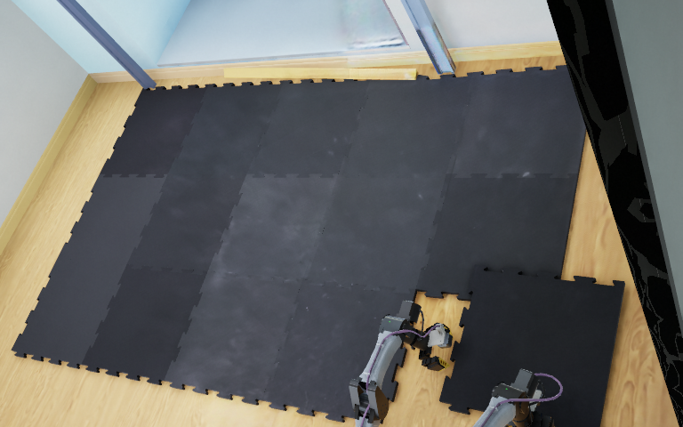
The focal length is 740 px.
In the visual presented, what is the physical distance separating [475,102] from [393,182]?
455mm

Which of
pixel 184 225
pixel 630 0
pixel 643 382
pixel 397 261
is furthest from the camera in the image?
pixel 184 225

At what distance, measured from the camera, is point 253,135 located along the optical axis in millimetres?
3395

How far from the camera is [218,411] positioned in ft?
8.87

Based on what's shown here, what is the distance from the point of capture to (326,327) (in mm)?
2661

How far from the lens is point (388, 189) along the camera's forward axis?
2872mm

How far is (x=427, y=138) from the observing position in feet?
9.57

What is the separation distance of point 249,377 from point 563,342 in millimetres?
1131

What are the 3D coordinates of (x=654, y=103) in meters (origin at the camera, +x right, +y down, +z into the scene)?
(0.399, -0.140, 0.938)

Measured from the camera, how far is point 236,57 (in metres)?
3.62

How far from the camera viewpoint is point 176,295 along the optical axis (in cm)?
307.9

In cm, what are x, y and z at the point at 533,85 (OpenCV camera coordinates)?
(73.4, -48.9, 281.9)

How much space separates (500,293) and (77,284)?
200.0 cm

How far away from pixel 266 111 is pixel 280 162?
1.137ft

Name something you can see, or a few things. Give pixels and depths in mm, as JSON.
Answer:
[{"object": "black floor tiles", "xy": [497, 212], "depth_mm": 2596}]

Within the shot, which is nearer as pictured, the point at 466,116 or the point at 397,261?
the point at 397,261

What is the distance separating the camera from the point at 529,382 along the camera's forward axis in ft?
6.56

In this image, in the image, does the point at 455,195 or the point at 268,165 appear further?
the point at 268,165
